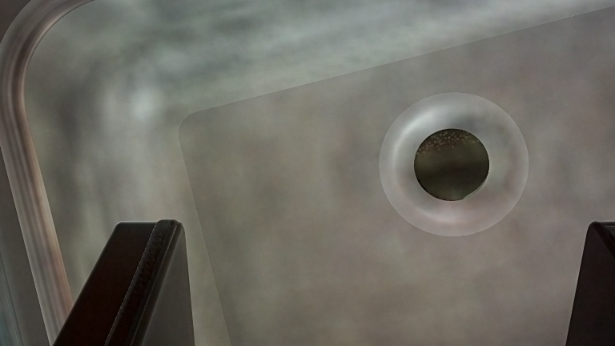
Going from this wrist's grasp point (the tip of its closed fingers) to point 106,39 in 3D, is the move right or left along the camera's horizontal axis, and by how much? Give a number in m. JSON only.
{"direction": "left", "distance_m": 0.116}

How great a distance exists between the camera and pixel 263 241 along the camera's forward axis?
1.443 ft

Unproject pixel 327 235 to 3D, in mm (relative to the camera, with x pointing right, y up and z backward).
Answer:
(12, -38, -440)

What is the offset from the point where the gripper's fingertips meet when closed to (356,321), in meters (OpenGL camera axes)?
(0.022, -0.077, -0.355)

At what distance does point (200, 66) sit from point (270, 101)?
0.046m

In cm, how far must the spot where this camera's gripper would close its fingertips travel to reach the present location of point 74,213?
30.5

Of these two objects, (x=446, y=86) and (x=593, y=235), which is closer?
(x=593, y=235)

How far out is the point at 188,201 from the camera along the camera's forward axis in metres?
0.440

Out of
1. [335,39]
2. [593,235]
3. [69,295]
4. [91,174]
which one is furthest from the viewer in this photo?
[335,39]

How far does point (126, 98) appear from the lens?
43.0 centimetres

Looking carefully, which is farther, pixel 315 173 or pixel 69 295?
pixel 315 173

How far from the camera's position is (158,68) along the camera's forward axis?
0.430 m

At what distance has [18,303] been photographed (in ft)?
1.063

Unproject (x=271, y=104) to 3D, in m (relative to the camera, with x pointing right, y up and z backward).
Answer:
(-0.022, 0.042, -0.441)

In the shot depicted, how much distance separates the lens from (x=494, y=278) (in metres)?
0.439

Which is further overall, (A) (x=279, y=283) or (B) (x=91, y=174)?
(A) (x=279, y=283)

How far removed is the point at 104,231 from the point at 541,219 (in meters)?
0.257

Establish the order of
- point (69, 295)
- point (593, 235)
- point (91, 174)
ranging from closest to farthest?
point (593, 235) < point (69, 295) < point (91, 174)

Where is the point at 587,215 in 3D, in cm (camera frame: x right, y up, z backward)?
(17.0, -2.6, -43.9)

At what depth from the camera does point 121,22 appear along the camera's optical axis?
14.73 inches

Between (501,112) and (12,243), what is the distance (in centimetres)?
28.5

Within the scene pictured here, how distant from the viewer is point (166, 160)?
440 mm

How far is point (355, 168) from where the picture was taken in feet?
1.449

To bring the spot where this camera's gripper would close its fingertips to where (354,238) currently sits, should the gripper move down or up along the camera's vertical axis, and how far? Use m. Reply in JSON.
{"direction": "down", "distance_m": 0.027}

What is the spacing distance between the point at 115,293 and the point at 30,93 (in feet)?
1.002

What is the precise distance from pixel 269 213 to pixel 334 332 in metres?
0.082

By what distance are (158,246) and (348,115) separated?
377 millimetres
